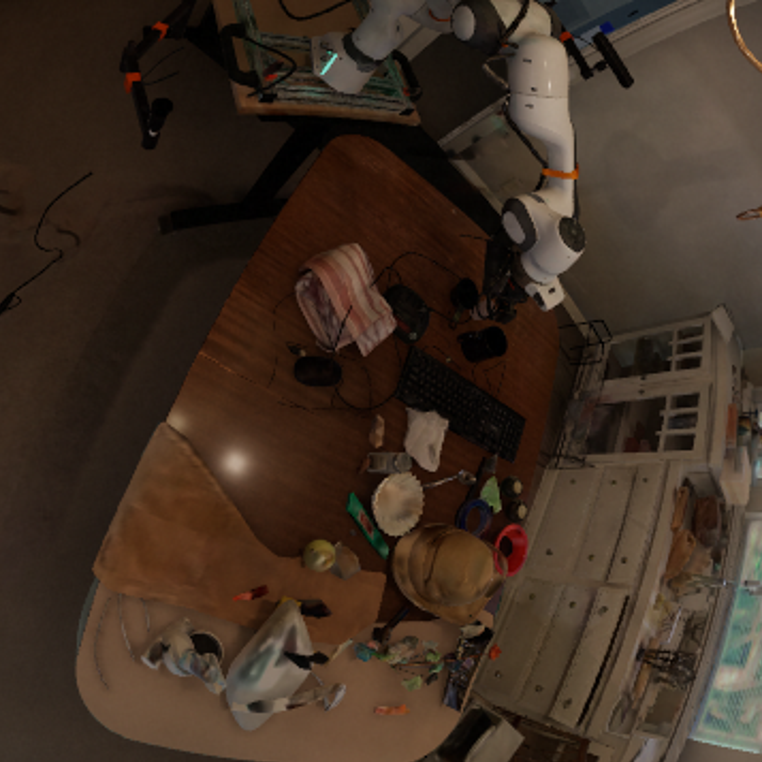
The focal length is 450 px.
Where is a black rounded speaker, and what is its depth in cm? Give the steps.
Pixel: (395, 297)
Edge pixels: (399, 284), (418, 340)
Apparent span = √((418 - 399)² + (340 - 284)²) = 59 px
Actual span ≈ 14.0 cm
Depth = focal length × actual span / apparent span = 450 × 14.0 / 59 = 106.8 cm
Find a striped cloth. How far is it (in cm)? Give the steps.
Pixel: (348, 265)
Edge pixels: (320, 252), (367, 356)
Apparent span = √((367 - 320)² + (356 - 252)²) = 114 px
Actual span ≈ 24.4 cm
Depth = focal length × actual span / apparent span = 450 × 24.4 / 114 = 96.3 cm
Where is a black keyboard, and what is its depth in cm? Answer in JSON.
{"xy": [481, 419], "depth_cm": 117.7}
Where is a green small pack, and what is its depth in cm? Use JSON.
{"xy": [359, 513], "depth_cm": 94.8}
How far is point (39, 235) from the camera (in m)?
1.198
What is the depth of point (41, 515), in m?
1.166
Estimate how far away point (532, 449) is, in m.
1.329
